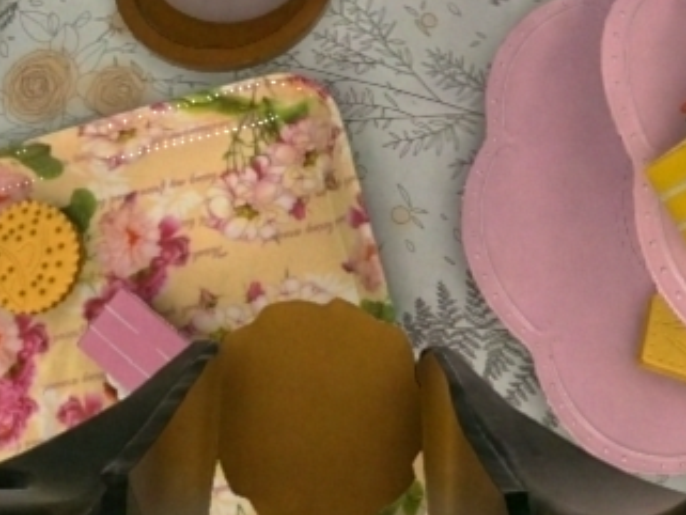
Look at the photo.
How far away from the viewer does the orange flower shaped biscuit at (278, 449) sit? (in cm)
Approximately 14.2 centimeters.
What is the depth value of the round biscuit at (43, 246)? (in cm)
I'd say 34.1 centimeters.
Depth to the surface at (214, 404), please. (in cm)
Around 13.6 centimeters.
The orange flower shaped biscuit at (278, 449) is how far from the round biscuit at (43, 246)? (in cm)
Straight line: 23.7 centimeters.
